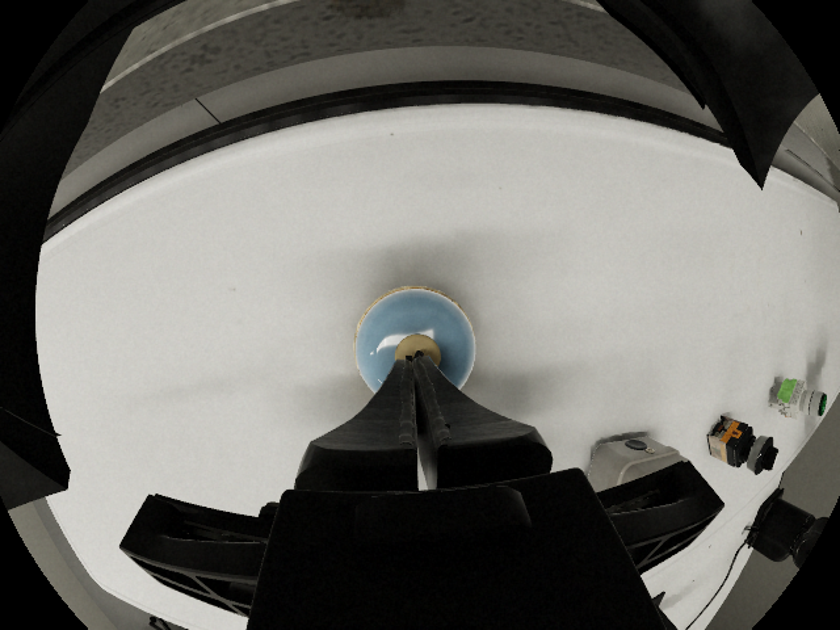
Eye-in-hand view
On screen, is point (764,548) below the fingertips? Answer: Yes
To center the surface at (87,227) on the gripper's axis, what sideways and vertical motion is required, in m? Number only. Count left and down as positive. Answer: (0.265, -0.081)
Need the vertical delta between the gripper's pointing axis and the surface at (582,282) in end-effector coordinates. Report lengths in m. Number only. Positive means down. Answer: -0.024
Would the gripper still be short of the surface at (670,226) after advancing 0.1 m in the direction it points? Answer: No
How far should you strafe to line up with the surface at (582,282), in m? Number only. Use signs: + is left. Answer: -0.102
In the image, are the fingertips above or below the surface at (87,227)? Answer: Below
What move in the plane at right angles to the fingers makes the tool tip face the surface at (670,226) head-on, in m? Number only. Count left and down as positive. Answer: (-0.190, -0.065)
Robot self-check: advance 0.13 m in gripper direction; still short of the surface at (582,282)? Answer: No
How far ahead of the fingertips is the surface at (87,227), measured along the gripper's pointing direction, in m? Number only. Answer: 0.072
